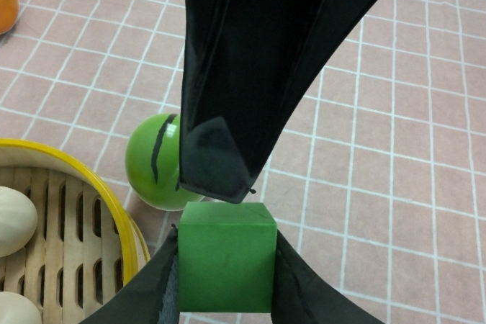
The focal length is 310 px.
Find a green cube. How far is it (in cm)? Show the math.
Location: (239, 255)
Opposite edges: (178, 256), (275, 257)
Apparent size = sqrt((275 - 178)^2 + (257 - 256)^2) = 97 px
True size ≈ 3.4 cm
Distance from the camera = focal length * true size / apparent size = 310 * 3.4 / 97 = 10.9 cm
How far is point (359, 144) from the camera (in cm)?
30.5
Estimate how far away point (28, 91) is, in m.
0.315
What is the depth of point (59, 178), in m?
0.253
